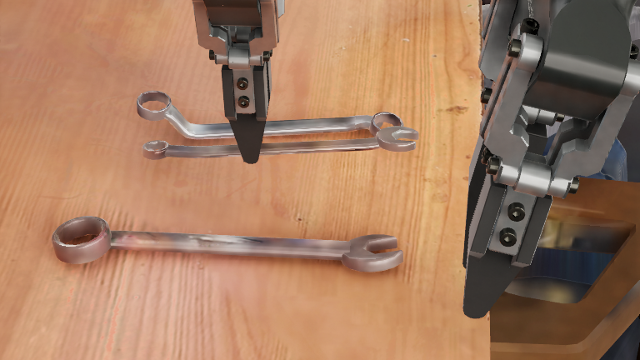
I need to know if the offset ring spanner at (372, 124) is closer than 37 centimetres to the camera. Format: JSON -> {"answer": false}
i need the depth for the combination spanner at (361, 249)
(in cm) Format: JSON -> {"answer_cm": 81.7}
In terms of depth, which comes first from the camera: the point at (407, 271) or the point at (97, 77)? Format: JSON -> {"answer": "point at (407, 271)"}
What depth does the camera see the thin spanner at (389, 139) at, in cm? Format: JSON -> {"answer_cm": 84.3}
